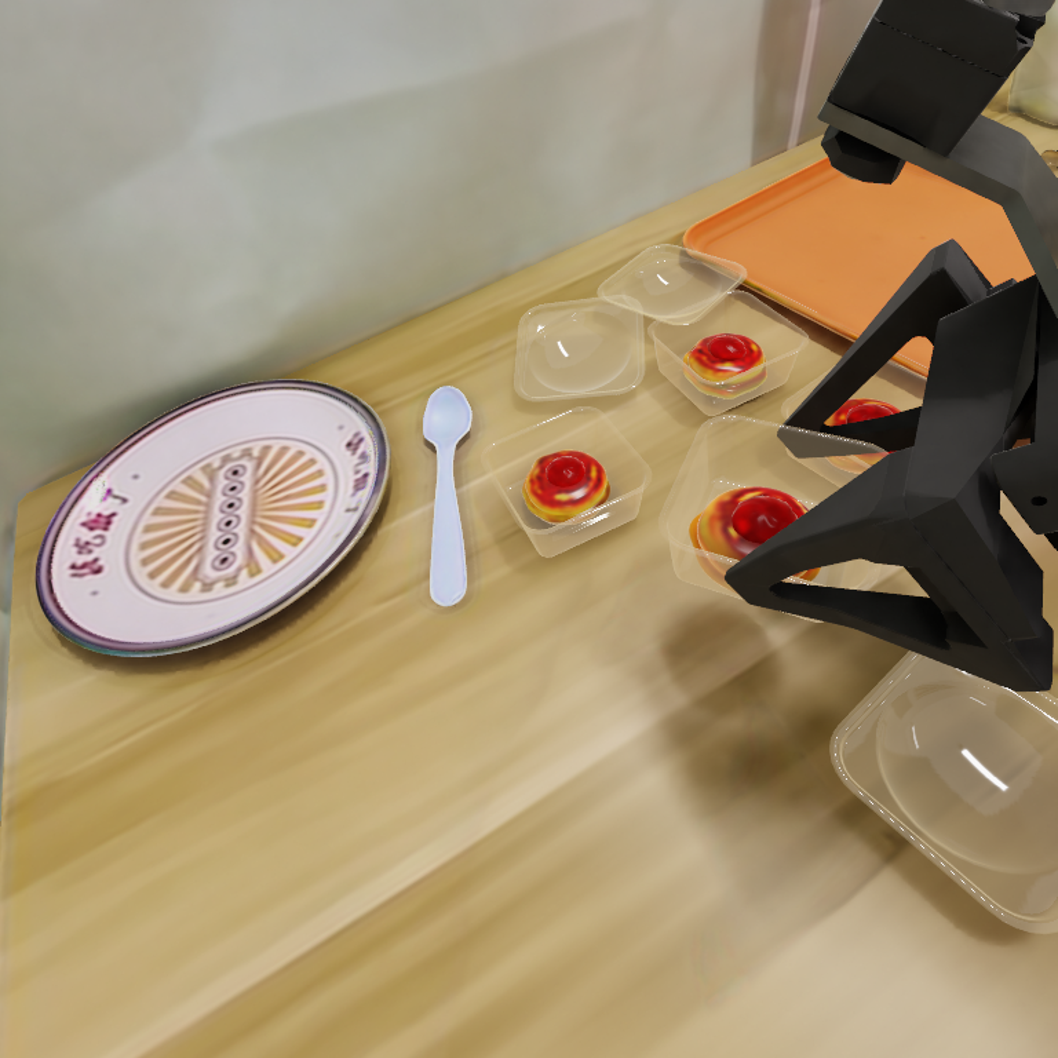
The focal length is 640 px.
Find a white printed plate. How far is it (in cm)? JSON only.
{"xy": [142, 521], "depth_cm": 36.7}
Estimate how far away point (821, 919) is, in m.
0.208
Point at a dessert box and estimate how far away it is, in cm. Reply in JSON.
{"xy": [737, 306], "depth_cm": 38.2}
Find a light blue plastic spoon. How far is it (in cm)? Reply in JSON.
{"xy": [453, 413], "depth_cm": 38.6}
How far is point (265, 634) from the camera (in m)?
0.310
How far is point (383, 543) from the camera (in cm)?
33.5
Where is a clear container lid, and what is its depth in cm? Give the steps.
Pixel: (562, 360)
Opposite edges: (516, 354), (644, 342)
Apparent size = √((644 − 516)² + (354 − 342)²) = 129 px
True size ≈ 7.8 cm
Distance from the camera = focal length × true size ÷ apparent size = 640 × 7.8 ÷ 129 = 38.7 cm
